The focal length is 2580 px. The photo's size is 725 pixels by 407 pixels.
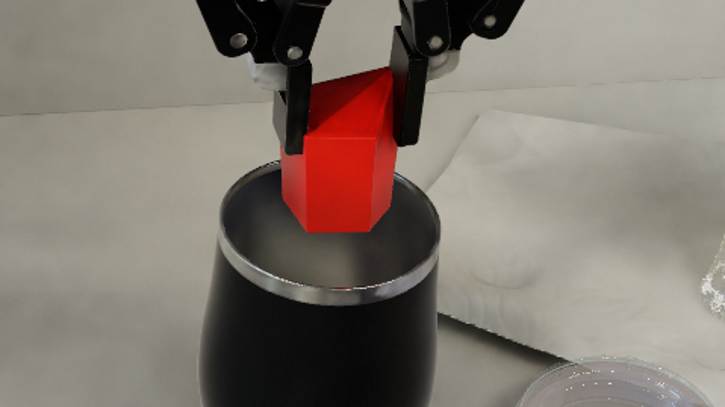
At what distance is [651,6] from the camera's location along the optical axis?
119.0 centimetres

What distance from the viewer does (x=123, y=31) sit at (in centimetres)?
113.7

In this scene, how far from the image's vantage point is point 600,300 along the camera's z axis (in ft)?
3.47

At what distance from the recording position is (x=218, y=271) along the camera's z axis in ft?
3.00

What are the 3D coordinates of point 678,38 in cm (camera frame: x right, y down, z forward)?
(14.8, -7.7, 120.5)

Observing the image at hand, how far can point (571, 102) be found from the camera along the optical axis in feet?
3.93

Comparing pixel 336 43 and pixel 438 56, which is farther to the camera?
pixel 336 43

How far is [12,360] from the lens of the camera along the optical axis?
1.02 metres

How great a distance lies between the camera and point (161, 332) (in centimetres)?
103.9

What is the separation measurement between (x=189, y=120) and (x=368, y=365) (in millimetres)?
282

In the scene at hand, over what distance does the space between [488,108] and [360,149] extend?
32.3cm

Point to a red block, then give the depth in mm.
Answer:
(330, 159), 871 mm

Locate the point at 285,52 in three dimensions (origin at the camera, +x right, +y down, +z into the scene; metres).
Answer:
(-0.025, -0.049, 0.842)

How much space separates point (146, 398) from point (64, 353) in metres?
0.04

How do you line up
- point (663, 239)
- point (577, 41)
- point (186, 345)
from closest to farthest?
point (186, 345) → point (663, 239) → point (577, 41)

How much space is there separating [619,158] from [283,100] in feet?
0.98

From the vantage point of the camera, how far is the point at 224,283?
90.9cm

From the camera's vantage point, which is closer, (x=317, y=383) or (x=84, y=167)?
(x=317, y=383)
